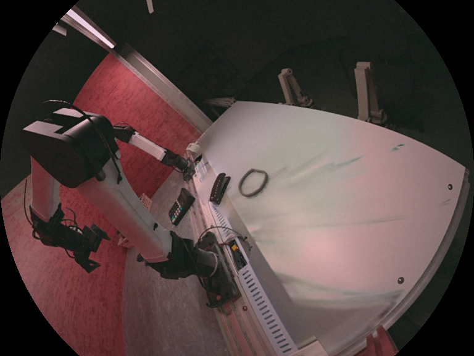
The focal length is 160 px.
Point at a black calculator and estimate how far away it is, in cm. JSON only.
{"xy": [186, 203], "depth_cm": 61.5}
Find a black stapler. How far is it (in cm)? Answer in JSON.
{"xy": [216, 188], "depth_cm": 50.5}
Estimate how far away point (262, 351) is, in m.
0.169
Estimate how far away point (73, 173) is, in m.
0.113
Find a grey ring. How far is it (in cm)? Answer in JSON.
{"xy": [248, 173], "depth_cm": 48.8}
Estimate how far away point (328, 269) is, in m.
0.211
